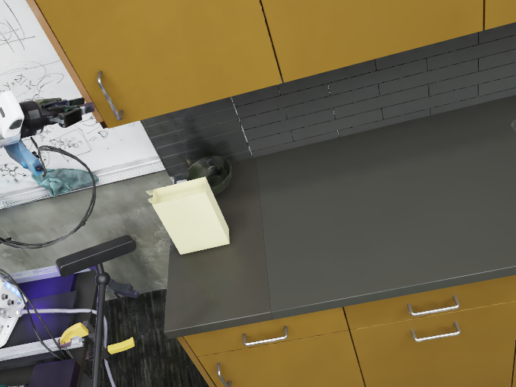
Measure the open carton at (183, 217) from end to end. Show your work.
Physical span ≈ 17.1 cm
Edge pixels: (162, 223), (219, 209)
Span in the image = √((219 − 162)² + (223 − 209)²) = 59 px
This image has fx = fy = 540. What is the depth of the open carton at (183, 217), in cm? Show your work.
Depth = focal length × physical span / span in the image = 540 × 17.1 / 59 = 156.5 cm
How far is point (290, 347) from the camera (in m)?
1.588
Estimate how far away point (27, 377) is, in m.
1.417
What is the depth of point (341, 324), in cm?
151.4
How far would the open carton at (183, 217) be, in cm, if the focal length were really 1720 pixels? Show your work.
Depth = focal length × physical span / span in the image = 1720 × 17.1 / 59 = 498.5 cm
